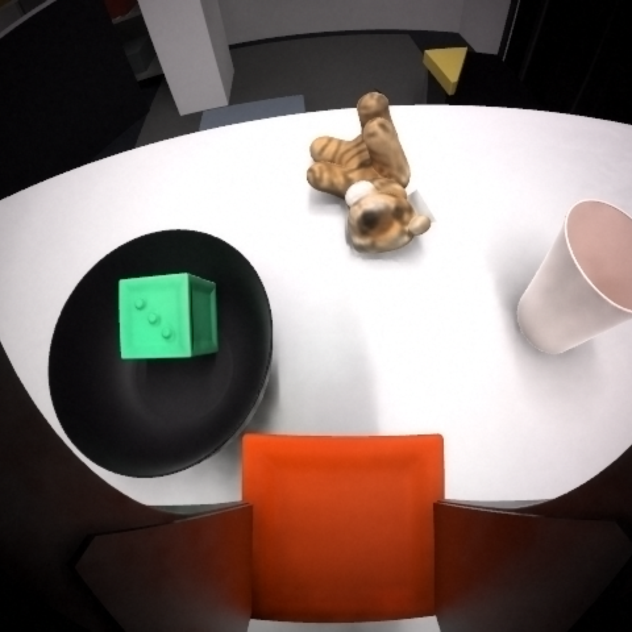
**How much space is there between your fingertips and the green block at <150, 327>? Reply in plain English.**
0.174 m from the fingertips.

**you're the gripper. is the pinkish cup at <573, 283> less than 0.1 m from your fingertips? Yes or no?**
no

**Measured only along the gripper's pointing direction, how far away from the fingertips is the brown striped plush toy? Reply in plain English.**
Roughly 0.229 m.

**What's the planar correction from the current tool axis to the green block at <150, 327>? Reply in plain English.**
It's 0.120 m to the left and 0.019 m up.

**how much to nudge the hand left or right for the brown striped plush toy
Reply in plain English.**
My estimate is 0.031 m to the right.

